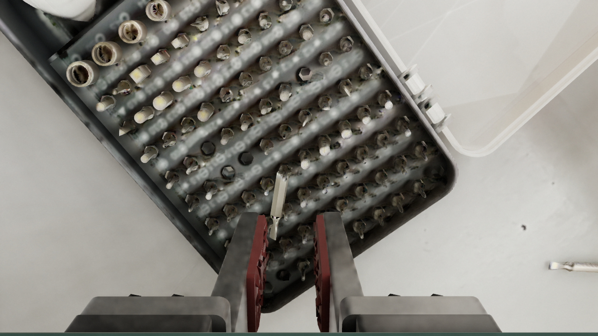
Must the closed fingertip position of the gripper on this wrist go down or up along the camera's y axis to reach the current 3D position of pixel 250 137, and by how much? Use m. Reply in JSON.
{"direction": "up", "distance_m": 0.033}

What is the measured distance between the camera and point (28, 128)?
0.223 metres

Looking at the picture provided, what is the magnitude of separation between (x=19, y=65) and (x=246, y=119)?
0.355 feet

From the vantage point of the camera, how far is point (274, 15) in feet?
0.564

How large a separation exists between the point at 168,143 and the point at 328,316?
0.083 metres

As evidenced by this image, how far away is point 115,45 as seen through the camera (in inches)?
6.63

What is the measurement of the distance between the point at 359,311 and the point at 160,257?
169mm

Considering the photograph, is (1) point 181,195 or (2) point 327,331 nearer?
(2) point 327,331

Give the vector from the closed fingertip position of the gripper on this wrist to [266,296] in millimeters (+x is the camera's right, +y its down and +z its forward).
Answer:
(-10, 27, 37)

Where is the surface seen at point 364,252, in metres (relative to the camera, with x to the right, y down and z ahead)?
(0.030, 0.039, 0.240)

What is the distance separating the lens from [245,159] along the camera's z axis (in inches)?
7.55

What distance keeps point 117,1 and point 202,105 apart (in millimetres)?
44

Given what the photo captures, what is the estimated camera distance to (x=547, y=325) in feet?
0.823

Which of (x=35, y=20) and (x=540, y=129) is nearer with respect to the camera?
(x=35, y=20)

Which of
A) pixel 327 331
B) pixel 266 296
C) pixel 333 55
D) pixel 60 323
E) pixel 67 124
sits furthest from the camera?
pixel 60 323

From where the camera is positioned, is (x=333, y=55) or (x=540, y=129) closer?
(x=333, y=55)

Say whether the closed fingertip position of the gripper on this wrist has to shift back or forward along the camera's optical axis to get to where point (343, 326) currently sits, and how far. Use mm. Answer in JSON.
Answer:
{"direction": "back", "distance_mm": 75}

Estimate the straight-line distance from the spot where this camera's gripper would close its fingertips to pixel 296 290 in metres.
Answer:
0.037

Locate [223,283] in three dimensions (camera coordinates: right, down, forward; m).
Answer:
(-0.017, 0.026, 0.119)

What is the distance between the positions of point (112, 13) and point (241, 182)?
0.072 metres

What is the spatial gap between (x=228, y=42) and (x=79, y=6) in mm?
53

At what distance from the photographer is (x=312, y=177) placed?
188 mm

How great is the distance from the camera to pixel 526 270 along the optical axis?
24.3 cm

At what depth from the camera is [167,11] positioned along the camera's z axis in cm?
16.3

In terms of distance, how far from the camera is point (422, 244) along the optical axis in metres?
0.239

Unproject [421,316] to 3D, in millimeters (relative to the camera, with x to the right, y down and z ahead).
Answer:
(21, 25, 88)

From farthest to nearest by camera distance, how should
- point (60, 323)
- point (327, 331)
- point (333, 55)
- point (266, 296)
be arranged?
point (60, 323), point (266, 296), point (333, 55), point (327, 331)
